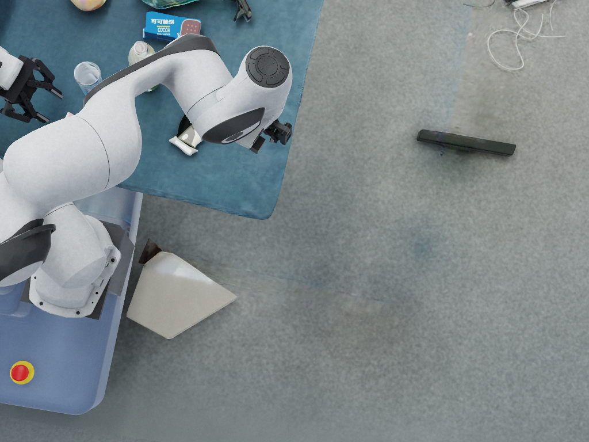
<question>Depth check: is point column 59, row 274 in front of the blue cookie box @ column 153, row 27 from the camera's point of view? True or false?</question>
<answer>True</answer>
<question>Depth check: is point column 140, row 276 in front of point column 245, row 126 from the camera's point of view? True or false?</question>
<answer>False</answer>
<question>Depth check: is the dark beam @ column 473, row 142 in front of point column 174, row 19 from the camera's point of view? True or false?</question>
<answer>False</answer>
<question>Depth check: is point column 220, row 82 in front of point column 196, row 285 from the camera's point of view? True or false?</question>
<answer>True</answer>
